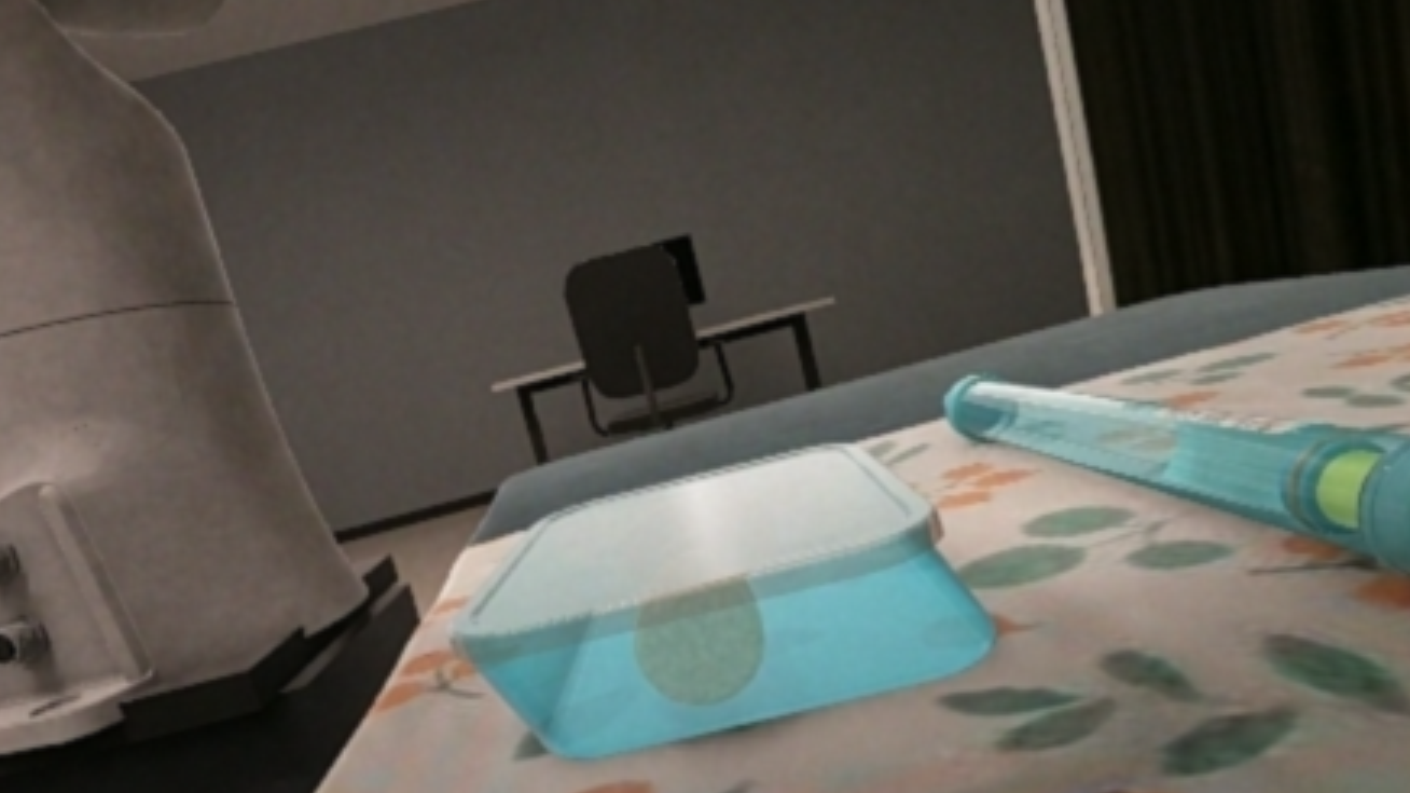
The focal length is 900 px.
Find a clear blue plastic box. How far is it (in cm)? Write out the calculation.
Location: (784, 655)
Edges: (520, 718), (979, 602)
Span in pixels = √((979 - 520)² + (718 - 602)²) = 473 px
Actual span ≈ 10.5 cm
Distance = focal length · actual span / span in pixels = 900 · 10.5 / 473 = 20.0 cm
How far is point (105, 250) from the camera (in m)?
0.34
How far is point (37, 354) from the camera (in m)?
0.33
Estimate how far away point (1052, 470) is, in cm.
35.0
